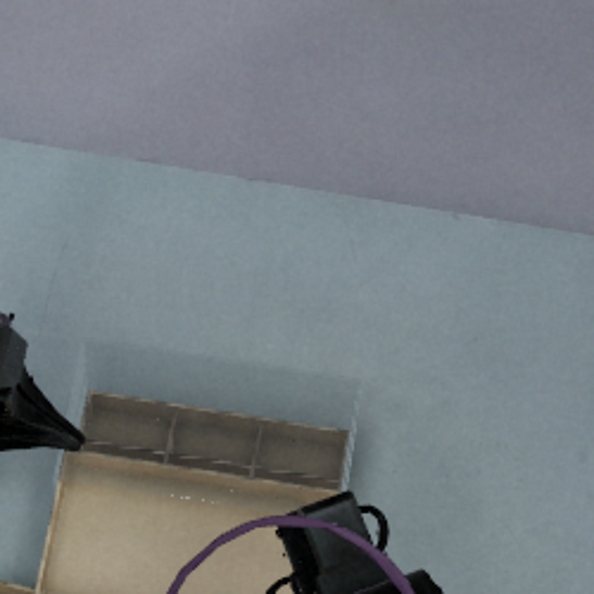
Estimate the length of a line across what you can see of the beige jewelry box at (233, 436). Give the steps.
True size: about 23.5 cm
Endpoints: (66, 412), (351, 454)
Apparent size = sqrt((351 - 66)^2 + (454 - 412)^2) = 288 px
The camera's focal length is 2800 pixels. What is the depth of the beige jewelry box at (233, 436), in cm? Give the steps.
Distance from the camera = focal length * true size / apparent size = 2800 * 23.5 / 288 = 228.5 cm
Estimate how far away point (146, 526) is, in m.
2.282
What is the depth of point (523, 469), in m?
2.381
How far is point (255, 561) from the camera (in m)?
2.262
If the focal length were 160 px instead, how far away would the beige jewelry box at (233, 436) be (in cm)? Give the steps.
Distance from the camera = focal length * true size / apparent size = 160 * 23.5 / 288 = 13.1 cm
